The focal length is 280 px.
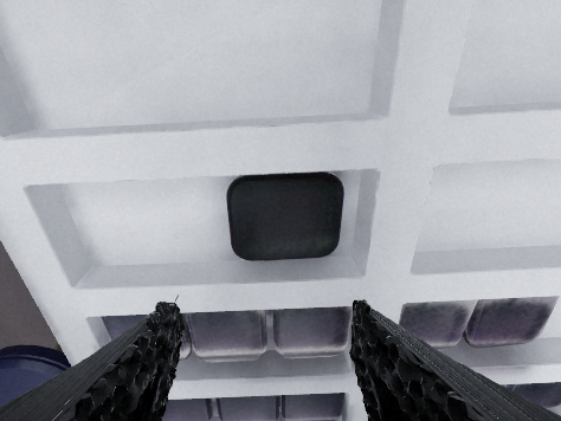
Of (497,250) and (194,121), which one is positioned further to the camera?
(497,250)

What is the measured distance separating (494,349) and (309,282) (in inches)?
4.86

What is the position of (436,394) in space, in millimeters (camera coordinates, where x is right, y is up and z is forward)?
(27, -33, 51)

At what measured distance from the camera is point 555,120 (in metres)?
0.10

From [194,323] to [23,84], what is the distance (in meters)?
0.12

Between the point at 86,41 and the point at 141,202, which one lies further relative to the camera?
the point at 141,202

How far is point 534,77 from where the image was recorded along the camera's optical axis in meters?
0.11

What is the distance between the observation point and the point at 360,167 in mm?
98

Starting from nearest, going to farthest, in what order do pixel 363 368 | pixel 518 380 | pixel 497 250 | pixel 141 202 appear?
1. pixel 363 368
2. pixel 141 202
3. pixel 497 250
4. pixel 518 380

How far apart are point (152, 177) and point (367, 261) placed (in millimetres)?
87

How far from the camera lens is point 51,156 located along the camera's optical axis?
0.281 ft

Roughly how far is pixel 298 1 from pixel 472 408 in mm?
108

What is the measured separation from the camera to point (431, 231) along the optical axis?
0.430 ft

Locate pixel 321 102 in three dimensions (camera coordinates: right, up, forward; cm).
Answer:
(1.3, 3.8, 10.3)

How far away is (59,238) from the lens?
104mm

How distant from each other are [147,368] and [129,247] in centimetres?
7.1

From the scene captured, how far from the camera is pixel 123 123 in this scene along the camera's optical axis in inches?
3.88

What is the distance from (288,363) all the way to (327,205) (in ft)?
0.31

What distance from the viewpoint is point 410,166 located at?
0.326 ft

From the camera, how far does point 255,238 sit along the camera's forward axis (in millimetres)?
113

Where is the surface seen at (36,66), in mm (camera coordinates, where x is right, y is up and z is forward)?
(-82, 48, 88)

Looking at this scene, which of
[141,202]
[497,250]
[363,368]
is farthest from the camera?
[497,250]

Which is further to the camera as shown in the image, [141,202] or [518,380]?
[518,380]
